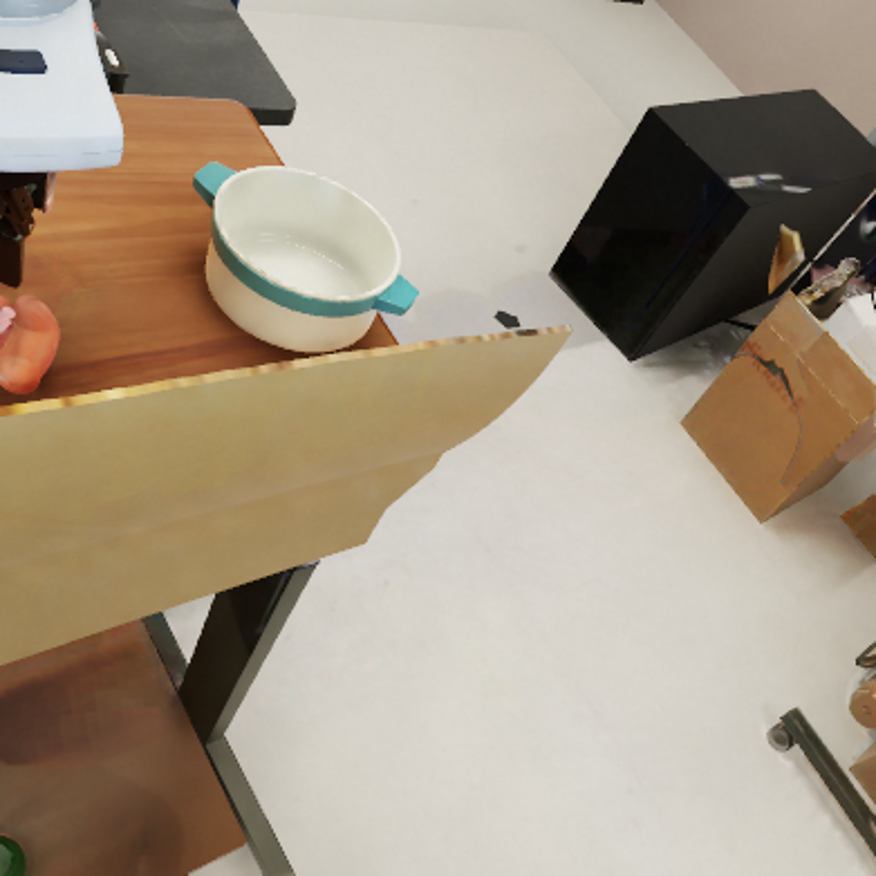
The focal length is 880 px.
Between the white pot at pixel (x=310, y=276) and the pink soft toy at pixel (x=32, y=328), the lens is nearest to the pink soft toy.
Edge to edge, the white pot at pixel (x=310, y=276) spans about five inches.
